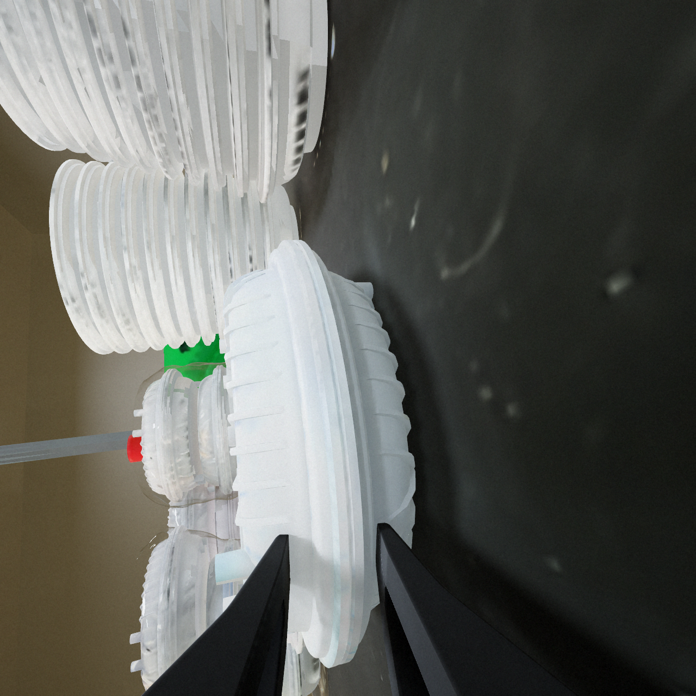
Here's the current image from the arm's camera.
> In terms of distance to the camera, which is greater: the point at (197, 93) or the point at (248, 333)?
The point at (197, 93), it's more distant.
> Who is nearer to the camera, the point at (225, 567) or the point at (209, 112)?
Pretty sure it's the point at (225, 567).
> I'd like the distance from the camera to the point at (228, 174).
Looks like 26.2 cm.
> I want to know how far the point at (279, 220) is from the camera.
The depth is 32.1 cm.
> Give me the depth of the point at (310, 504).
Approximately 10.1 cm.
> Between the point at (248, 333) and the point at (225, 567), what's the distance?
Looks like 6.6 cm.
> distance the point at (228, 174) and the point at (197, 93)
It's about 6.4 cm.
